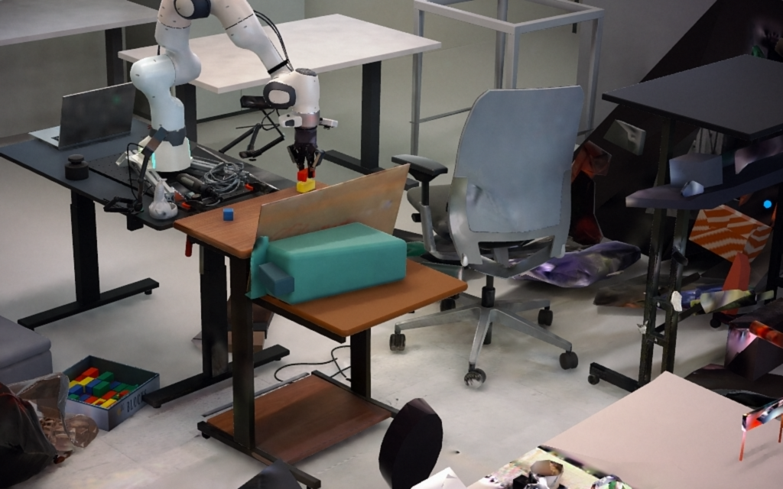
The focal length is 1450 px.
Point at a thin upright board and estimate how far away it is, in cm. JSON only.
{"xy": [373, 199], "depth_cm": 455.3}
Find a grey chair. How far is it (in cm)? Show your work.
Pixel: (527, 130)
Endpoints: (484, 382), (488, 89)
Size in pixels = √((488 - 484)² + (382 - 89)²) = 293 px
Physical size ≈ 105.4 cm
Depth = focal length × physical size / size in pixels = 1450 × 105.4 / 293 = 521.6 cm
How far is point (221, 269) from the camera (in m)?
4.928
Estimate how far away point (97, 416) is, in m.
4.774
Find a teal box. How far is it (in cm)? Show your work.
Pixel: (295, 260)
Endpoints: (250, 274), (406, 251)
Size in pixels = √((406 - 250)² + (274 - 251)²) = 158 px
Physical size ≈ 48.2 cm
Depth = focal length × physical size / size in pixels = 1450 × 48.2 / 158 = 442.3 cm
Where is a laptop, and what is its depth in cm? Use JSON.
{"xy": [78, 129], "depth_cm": 524.2}
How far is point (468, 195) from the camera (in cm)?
498.3
